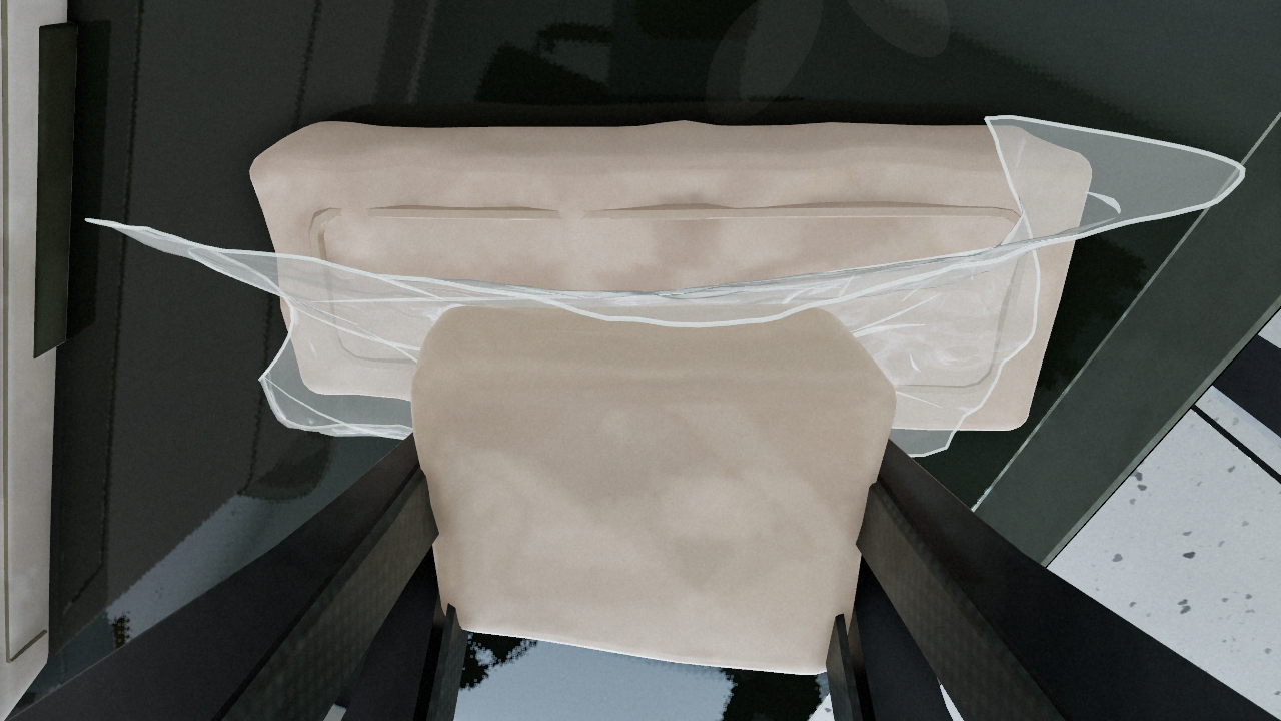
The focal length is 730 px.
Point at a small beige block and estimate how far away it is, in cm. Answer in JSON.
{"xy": [736, 567], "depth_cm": 8.5}
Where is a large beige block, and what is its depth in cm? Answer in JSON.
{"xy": [722, 217], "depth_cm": 11.6}
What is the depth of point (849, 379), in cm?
7.3
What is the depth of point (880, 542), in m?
0.076
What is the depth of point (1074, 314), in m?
0.150
